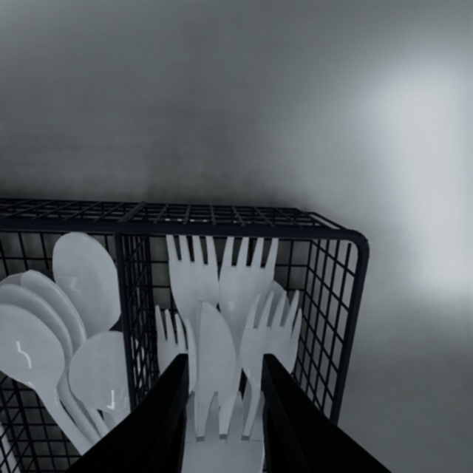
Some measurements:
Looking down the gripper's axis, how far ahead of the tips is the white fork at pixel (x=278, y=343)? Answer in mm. 65mm forward.
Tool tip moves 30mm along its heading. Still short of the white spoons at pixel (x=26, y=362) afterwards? Yes
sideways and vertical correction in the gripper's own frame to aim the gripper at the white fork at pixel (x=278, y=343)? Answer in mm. The alignment correction needed for the white fork at pixel (x=278, y=343) in gripper coordinates is 27mm to the right and 46mm down.
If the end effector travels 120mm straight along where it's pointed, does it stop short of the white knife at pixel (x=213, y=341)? No
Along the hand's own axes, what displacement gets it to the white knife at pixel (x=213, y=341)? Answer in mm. Go 6mm to the left, 38mm down and 58mm forward.
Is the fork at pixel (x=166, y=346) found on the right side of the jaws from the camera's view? No
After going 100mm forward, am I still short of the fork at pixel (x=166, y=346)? No
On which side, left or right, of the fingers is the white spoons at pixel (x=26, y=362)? Left, that's it.
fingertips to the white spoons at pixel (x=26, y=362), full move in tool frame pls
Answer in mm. In the end effector's own frame, reaching the white spoons at pixel (x=26, y=362) takes a move of 99mm to the left, 45mm down and 54mm forward.
